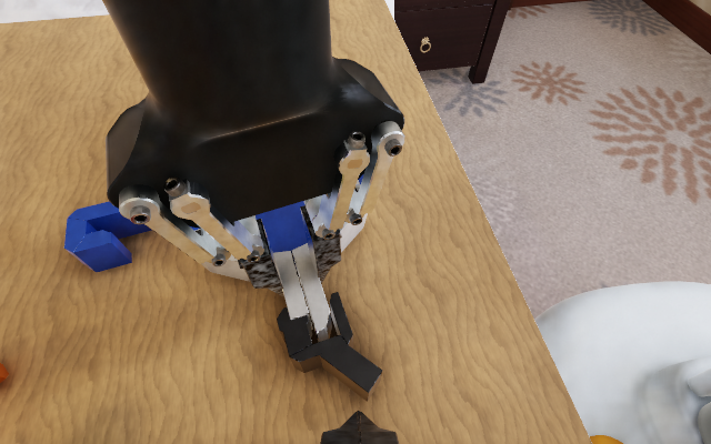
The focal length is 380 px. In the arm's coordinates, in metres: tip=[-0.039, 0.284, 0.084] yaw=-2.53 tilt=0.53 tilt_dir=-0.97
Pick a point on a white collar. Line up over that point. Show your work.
White collar: pixel (320, 354)
Going straight down, the gripper lands at: (357, 425)
Gap right in the picture ≈ -0.018 m
Gap up in the picture ≈ 0.027 m
Picture right, in the arm's axes = (cos(yaw), sin(yaw)) = (cos(-2.53), sin(-2.53)) = (-0.819, -0.574)
Picture up, in the arm's axes = (-sin(yaw), cos(yaw)) = (0.574, -0.819)
Move = gap right × picture right + gap up × picture up = -0.018 × (-0.819, -0.574) + 0.027 × (0.574, -0.819) = (0.030, -0.012) m
New position = tip + move = (-0.039, 0.284) + (0.030, -0.012) = (-0.009, 0.272) m
Distance to move = √(0.030² + (-0.012)²) = 0.032 m
Lined up before the move (within 0.02 m)? 0.032 ≥ 0.02, so no
